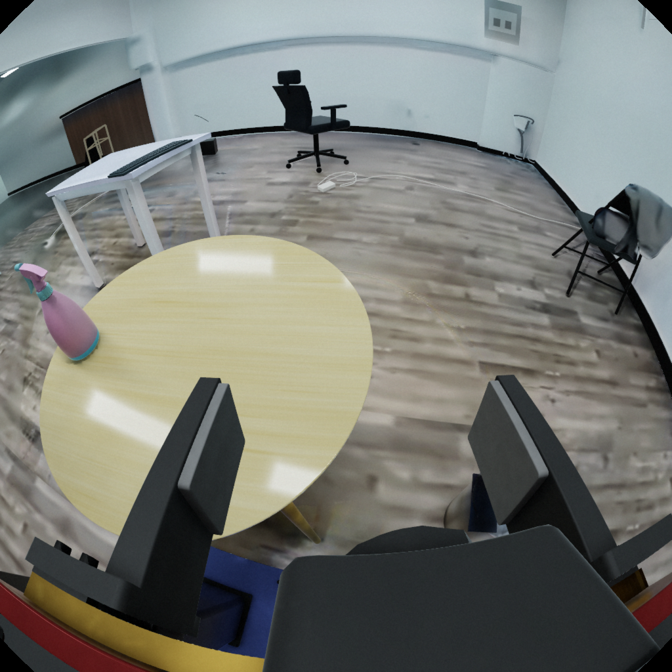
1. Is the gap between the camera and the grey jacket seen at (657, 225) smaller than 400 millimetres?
No
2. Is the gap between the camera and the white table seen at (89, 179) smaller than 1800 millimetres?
Yes
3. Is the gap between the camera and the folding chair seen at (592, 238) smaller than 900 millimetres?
No
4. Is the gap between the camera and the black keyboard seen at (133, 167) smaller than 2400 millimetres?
Yes
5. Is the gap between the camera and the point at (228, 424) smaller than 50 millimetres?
No
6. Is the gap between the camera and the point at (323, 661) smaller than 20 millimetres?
Yes
